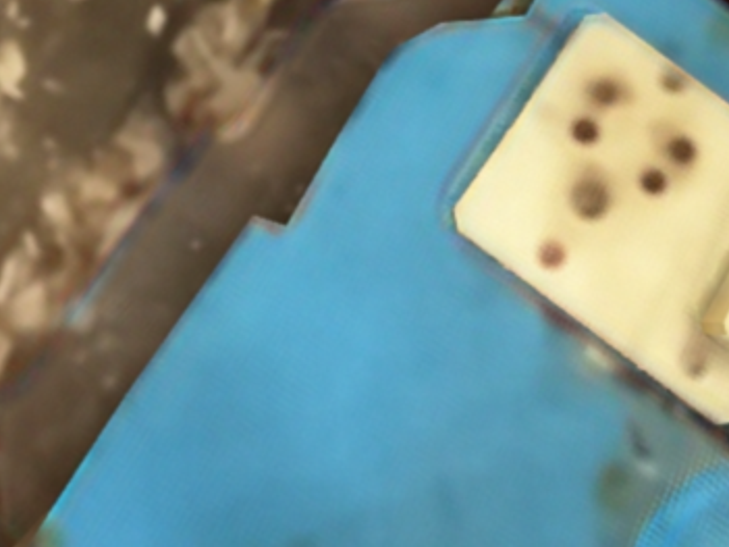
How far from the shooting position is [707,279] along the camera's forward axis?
12.4 cm

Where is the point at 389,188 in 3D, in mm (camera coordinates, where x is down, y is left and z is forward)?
(-17, -4, 117)

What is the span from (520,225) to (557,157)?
1.6cm

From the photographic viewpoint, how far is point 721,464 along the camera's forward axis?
124mm

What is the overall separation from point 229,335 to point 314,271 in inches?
0.76

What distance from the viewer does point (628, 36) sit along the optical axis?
0.412ft

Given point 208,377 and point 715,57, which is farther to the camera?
point 715,57

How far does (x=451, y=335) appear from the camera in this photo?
11.5cm

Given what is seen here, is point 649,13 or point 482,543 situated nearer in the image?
point 482,543

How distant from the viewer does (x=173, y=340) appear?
10.4 centimetres

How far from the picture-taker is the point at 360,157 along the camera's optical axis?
116mm

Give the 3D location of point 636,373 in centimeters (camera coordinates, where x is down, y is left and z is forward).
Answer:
(1.8, -5.0, 12.2)

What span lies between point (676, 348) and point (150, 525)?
10.0 cm

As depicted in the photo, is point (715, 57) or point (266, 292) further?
point (715, 57)

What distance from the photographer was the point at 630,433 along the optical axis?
121 mm

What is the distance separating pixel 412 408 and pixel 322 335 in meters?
0.02

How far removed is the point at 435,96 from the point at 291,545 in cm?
8.7

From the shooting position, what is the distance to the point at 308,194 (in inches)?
4.44

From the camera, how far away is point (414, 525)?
0.11m

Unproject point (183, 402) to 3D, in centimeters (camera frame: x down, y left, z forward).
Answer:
(2.2, 3.2, 10.3)
